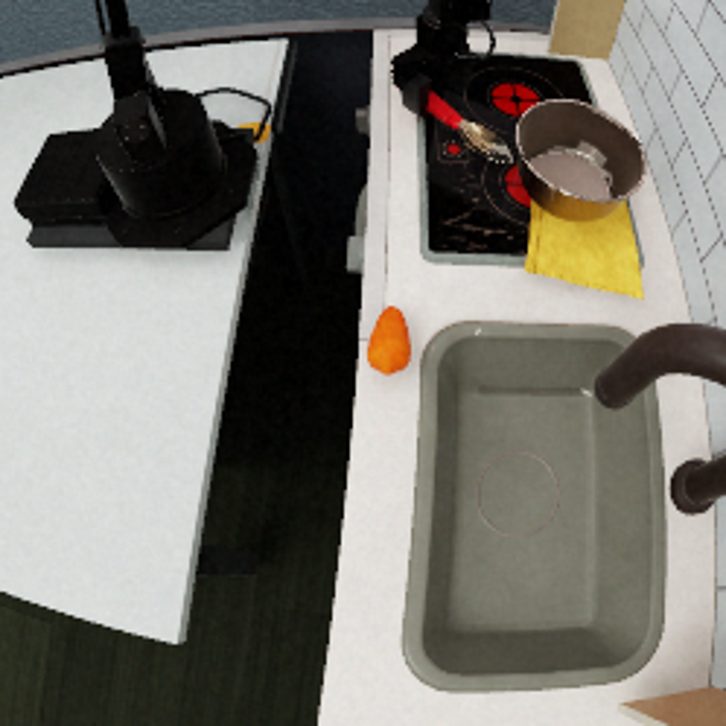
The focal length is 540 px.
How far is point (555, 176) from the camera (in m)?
0.44
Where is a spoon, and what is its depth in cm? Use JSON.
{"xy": [435, 106], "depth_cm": 48.8}
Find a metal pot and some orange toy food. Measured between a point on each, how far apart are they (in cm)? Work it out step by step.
Metal pot: at (584, 176), depth ≈ 43.2 cm
Orange toy food: at (392, 325), depth ≈ 37.7 cm
Difference in the image plane ≈ 23.4 cm
Depth difference = 43.2 − 37.7 = 5.5 cm
Straight-line distance = √(difference in the image plane² + depth difference²) = √(23.4² + 5.5²) = 24.0 cm
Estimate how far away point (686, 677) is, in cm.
23.8
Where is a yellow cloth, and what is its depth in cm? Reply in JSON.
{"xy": [596, 258], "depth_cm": 39.5}
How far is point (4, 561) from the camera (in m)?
0.36
